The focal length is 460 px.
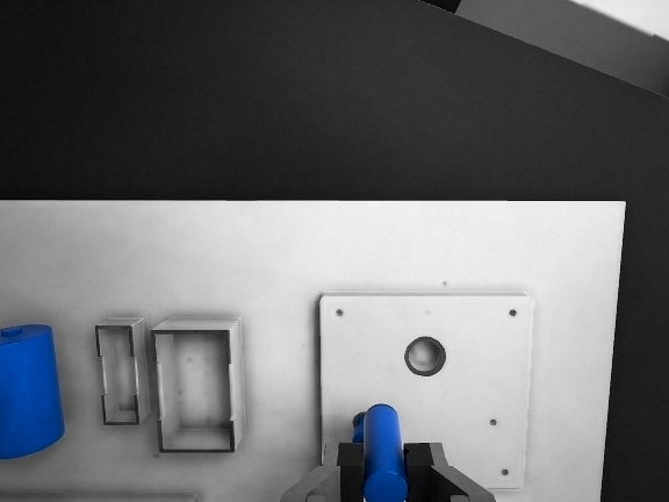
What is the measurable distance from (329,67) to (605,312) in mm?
195

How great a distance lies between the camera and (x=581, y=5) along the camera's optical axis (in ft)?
2.12

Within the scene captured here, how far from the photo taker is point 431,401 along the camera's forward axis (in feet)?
0.80

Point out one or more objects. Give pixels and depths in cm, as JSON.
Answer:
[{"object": "large blue battery", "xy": [27, 410], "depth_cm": 23.6}]

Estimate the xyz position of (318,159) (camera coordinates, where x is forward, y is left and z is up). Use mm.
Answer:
(242, 8, 48)

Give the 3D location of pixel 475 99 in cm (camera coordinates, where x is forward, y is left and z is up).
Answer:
(23.1, -7.3, 7.8)

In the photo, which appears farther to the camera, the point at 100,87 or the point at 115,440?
the point at 115,440

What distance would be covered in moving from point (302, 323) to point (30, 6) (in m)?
0.21

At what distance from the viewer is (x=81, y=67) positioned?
9.57 inches

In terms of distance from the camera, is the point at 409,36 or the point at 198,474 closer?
the point at 409,36

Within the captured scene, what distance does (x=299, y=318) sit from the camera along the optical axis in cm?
24.9

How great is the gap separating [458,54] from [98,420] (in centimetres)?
27.7

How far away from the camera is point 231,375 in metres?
0.24

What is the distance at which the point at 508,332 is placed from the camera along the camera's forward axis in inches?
9.20

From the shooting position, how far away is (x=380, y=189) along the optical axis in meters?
0.24

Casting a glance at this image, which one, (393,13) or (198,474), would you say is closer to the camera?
(393,13)

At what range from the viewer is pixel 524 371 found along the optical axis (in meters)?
0.24

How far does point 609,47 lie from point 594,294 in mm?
594
